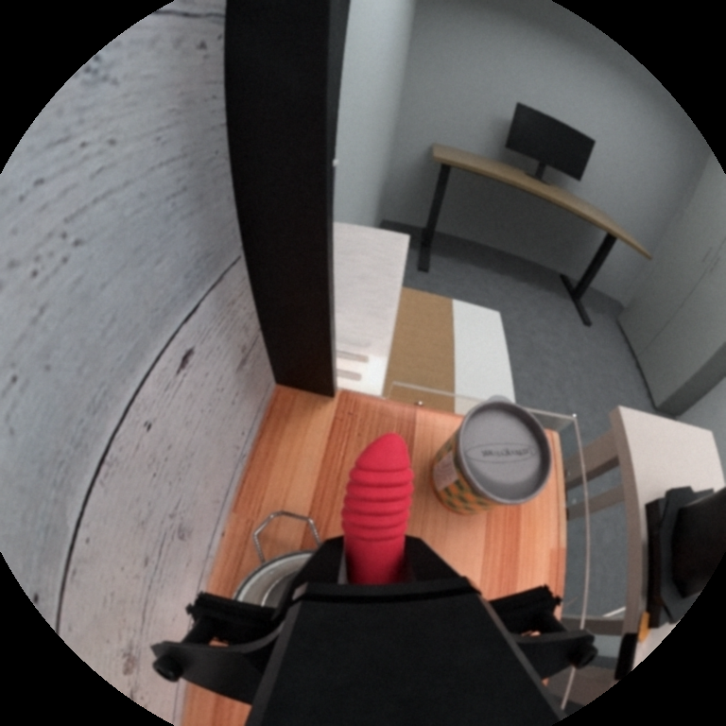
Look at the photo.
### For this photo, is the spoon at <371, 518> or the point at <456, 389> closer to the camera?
The spoon at <371, 518>

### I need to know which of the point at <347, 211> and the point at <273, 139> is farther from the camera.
The point at <347, 211>

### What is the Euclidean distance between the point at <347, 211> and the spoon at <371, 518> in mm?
943 mm

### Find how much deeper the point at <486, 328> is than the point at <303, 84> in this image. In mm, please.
404 mm

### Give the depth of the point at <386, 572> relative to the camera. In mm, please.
76 mm

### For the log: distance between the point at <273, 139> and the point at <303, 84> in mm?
25 mm

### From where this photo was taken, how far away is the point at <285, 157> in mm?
84 mm

